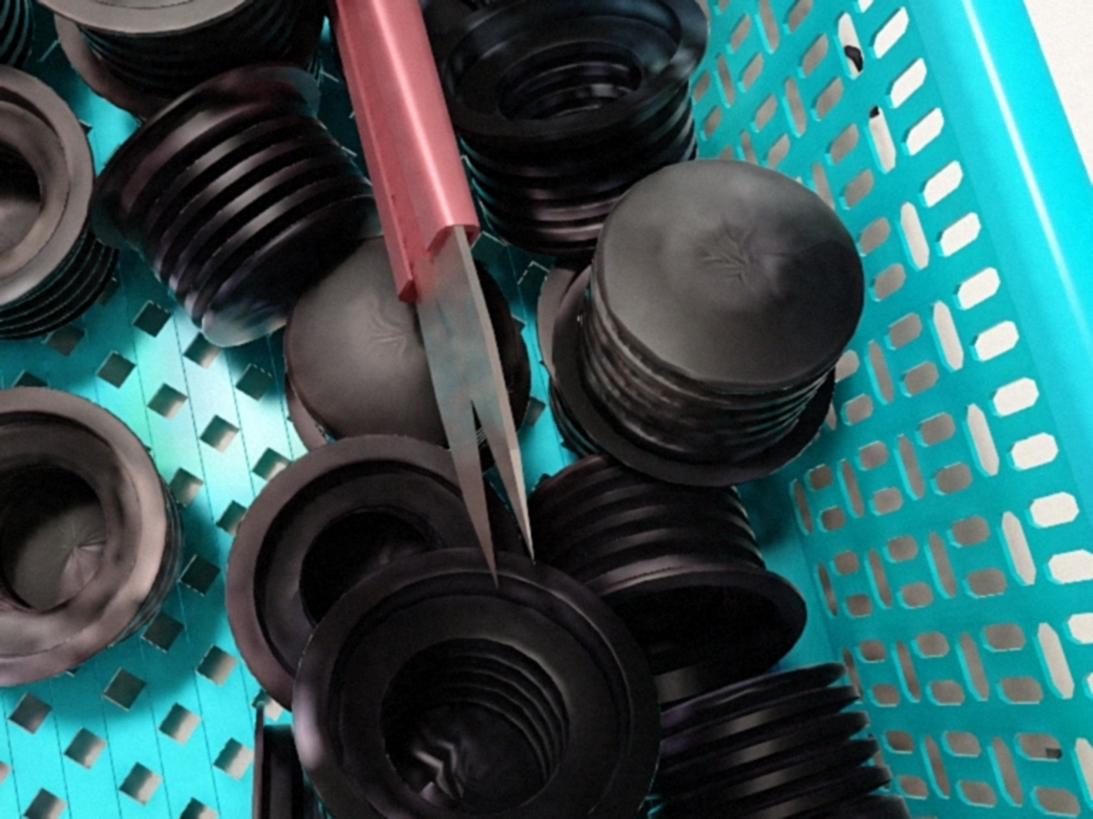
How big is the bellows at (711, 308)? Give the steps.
Actual span: about 4.1 cm
Edges: (652, 479), (761, 165)
Span in pixels = sqrt((761 - 652)^2 + (479 - 165)^2) = 332 px
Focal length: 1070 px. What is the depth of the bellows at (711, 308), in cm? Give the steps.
Distance from the camera = focal length * actual span / span in pixels = 1070 * 4.1 / 332 = 13.2 cm
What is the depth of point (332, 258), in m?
0.149
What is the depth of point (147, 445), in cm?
16.4
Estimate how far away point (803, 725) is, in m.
0.132
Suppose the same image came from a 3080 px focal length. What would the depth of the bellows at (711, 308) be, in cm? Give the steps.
Distance from the camera = focal length * actual span / span in pixels = 3080 * 4.1 / 332 = 38.0 cm
